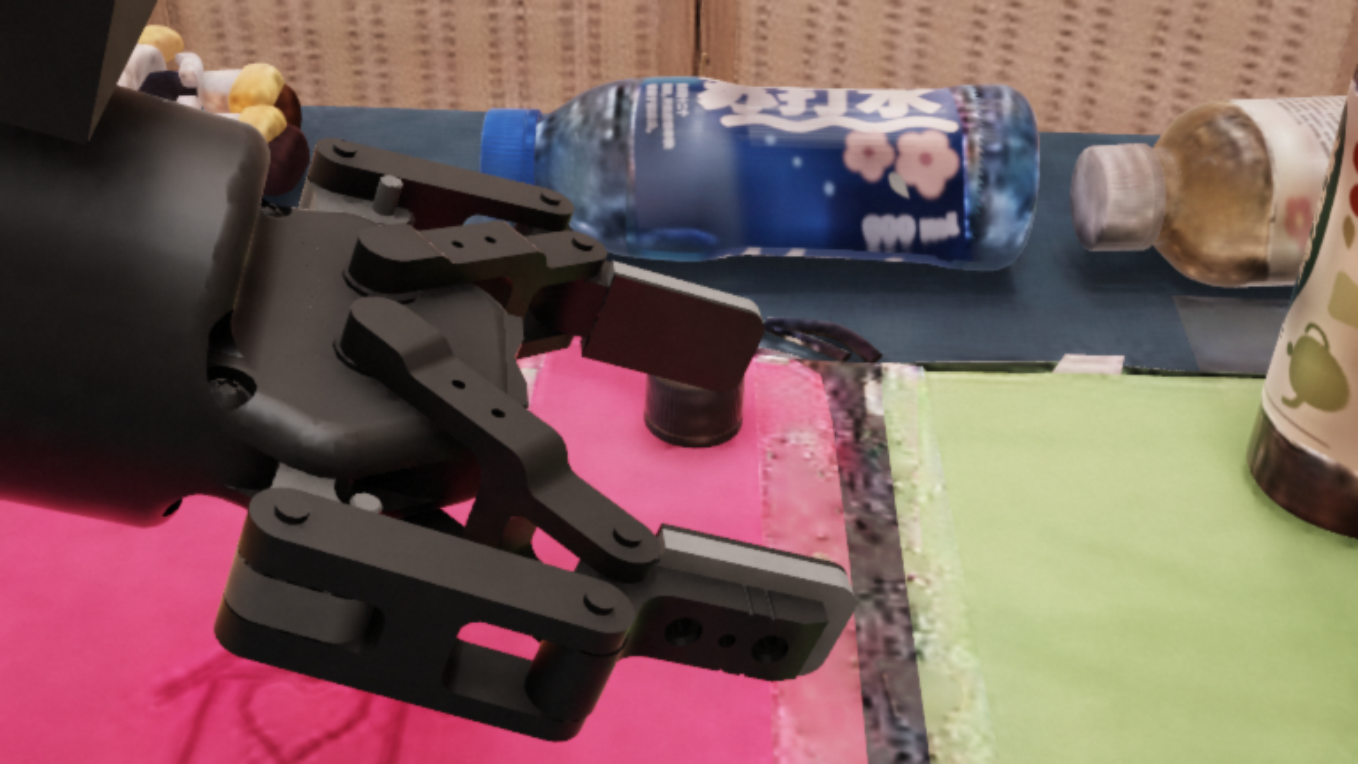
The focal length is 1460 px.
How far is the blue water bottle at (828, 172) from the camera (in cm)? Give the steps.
True size ≈ 18.5 cm
Endpoints: (534, 164), (1039, 179)
Size in the image = √((1039 − 534)² + (179 − 164)²) = 505 px
Distance from the camera = focal length × true size / size in the image = 1460 × 18.5 / 505 = 53.5 cm
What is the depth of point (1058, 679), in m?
0.39
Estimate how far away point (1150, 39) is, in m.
1.05
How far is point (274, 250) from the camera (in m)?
0.27
